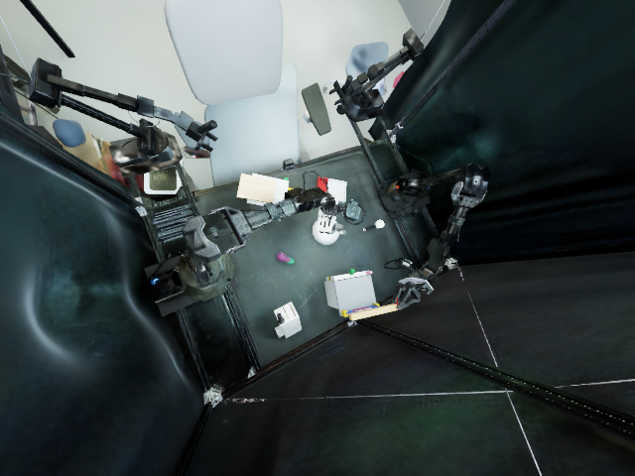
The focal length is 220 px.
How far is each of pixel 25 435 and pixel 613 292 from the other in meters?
1.011

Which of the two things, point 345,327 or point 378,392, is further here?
point 345,327

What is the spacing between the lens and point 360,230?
3.476 feet

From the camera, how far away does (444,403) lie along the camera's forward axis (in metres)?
0.388

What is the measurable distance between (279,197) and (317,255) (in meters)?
0.314

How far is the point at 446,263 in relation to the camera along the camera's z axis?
1142mm

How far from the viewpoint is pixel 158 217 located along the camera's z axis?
0.859 metres

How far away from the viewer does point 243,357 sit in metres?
0.838

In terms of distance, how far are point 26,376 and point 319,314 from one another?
0.769m

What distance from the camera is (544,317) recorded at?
48.9 centimetres

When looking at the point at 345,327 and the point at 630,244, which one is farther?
the point at 345,327

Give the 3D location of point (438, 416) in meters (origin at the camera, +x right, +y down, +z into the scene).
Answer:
(0.201, 0.297, 0.370)

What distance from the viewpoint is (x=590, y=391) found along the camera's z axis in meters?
0.308

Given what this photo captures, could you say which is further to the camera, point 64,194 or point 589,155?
point 589,155

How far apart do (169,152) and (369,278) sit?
0.913 meters

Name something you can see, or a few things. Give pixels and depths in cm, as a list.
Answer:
- dishwasher [352,289]: 83.2 cm
- wooden panel [245,191]: 78.0 cm

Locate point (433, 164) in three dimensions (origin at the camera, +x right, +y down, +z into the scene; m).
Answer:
(0.558, -0.357, 1.069)

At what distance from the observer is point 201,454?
1.751 ft
